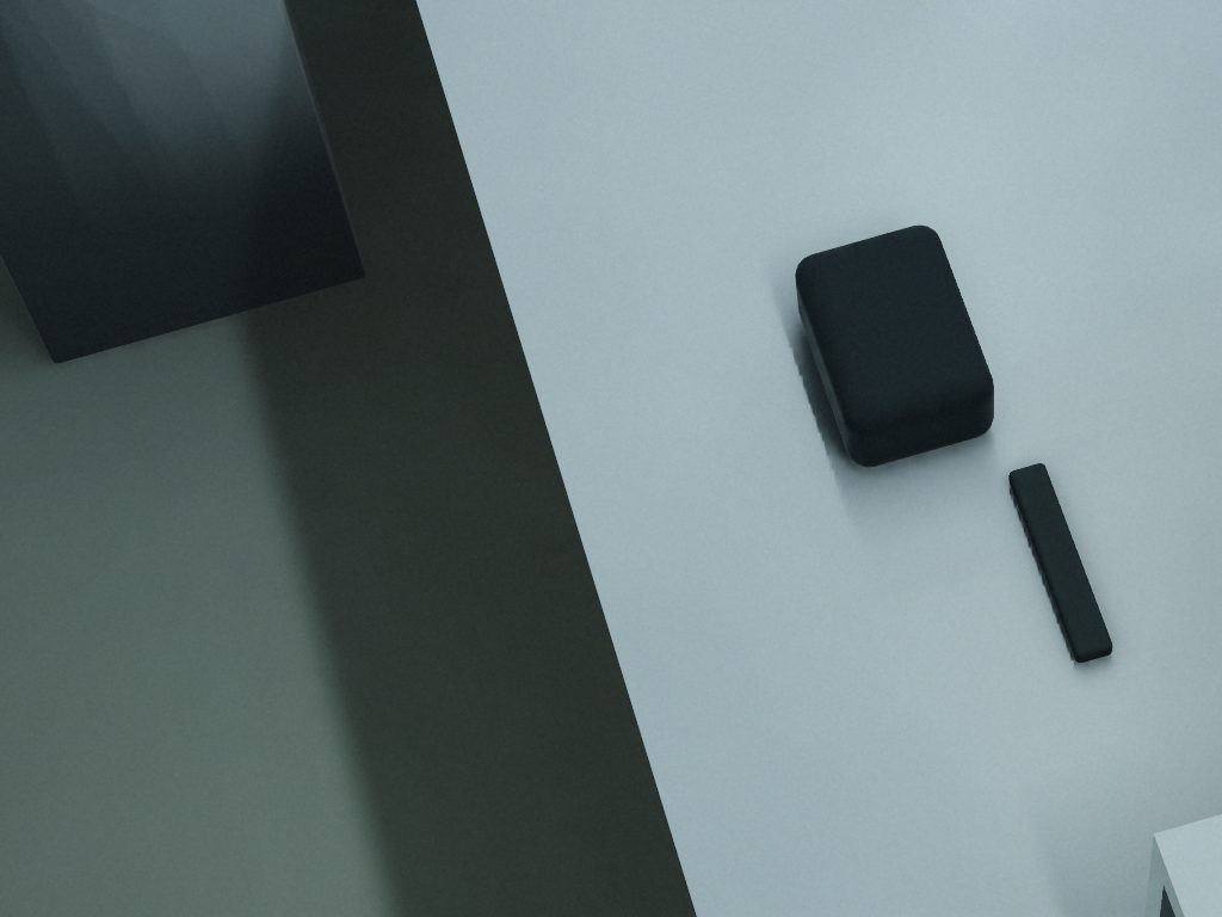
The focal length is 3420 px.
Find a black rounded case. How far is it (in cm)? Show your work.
Pixel: (886, 307)
Edges: (859, 241), (931, 449)
Span in the image = sqrt((931 - 859)^2 + (449 - 241)^2) = 220 px
Physical span: about 14.6 cm
Distance = focal length * physical span / span in the image = 3420 * 14.6 / 220 = 227.0 cm
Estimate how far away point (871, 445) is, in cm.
221.0
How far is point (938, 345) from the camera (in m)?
2.206
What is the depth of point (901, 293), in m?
2.227
